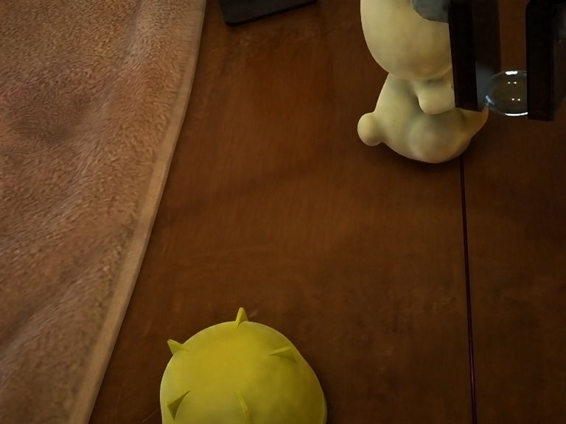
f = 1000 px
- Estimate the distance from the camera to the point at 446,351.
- 0.365 m.
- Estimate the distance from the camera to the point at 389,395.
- 0.356 m.
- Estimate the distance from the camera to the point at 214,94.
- 0.521 m.
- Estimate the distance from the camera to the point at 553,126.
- 0.444 m.
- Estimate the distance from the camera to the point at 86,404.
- 0.379 m.
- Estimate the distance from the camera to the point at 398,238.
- 0.413 m.
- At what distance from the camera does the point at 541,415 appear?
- 0.336 m.
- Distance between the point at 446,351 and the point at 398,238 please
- 0.064 m.
